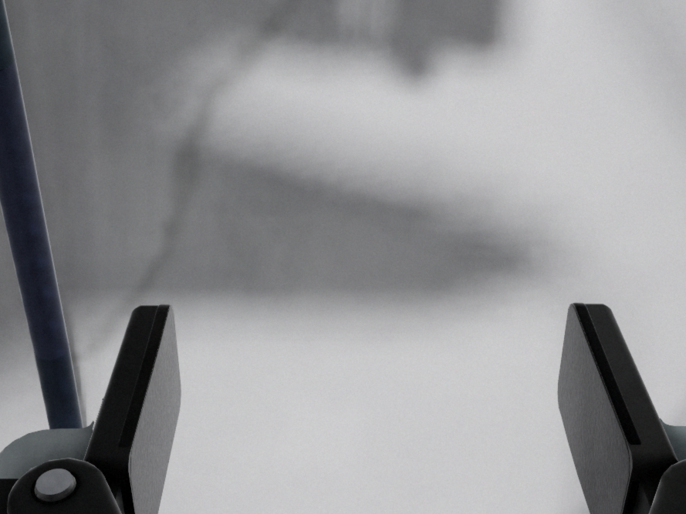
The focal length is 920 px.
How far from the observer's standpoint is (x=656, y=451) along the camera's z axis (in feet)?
0.395

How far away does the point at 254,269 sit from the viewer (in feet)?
0.863

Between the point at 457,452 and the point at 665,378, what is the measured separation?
0.229 ft

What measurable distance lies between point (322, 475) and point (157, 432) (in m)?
0.177

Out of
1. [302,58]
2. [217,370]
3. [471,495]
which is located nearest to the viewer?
[302,58]

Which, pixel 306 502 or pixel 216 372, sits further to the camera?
pixel 306 502

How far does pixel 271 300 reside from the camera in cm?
26.9

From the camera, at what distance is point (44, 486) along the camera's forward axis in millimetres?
110

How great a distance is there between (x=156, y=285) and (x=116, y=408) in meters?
0.142

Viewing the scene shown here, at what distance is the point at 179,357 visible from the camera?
28.0 cm

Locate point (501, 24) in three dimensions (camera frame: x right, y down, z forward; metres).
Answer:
(0.038, -0.057, 0.225)

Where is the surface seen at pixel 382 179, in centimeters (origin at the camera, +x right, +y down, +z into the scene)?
(1.1, -2.1, 24.8)

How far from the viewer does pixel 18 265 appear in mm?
207

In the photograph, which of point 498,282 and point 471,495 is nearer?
point 498,282

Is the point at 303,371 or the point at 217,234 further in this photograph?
the point at 303,371

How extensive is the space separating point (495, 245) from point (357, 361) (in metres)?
0.056

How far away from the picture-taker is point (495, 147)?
0.243m

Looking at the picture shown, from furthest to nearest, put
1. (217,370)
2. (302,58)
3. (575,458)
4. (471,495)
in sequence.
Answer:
(471,495), (217,370), (302,58), (575,458)

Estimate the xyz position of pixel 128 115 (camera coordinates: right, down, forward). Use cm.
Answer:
(-5.5, -3.7, 23.7)

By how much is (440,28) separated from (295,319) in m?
0.096

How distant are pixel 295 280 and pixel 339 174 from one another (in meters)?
0.037

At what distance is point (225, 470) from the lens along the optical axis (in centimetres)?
30.7

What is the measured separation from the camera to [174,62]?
0.754 ft
